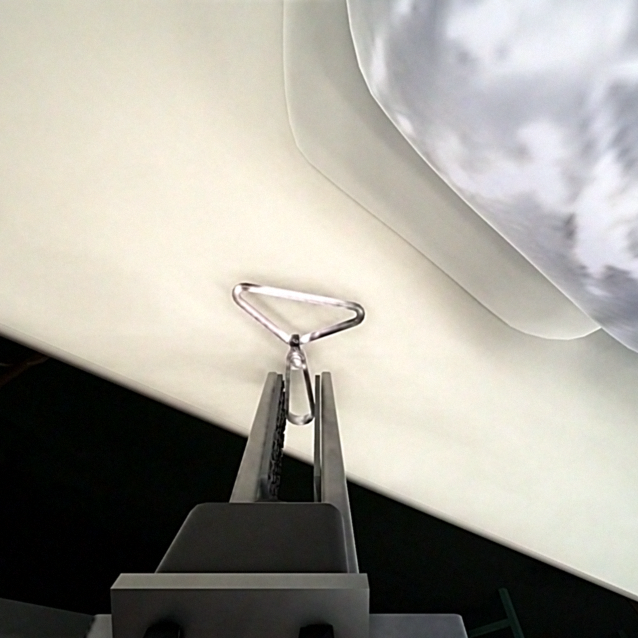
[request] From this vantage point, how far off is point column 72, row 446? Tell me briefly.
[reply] Approximately 1450 mm.
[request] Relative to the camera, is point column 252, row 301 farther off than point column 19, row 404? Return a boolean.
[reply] false
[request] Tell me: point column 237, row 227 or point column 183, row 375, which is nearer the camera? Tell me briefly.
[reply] It's point column 237, row 227.
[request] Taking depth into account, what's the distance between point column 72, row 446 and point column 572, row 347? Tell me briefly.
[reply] approx 1796 mm
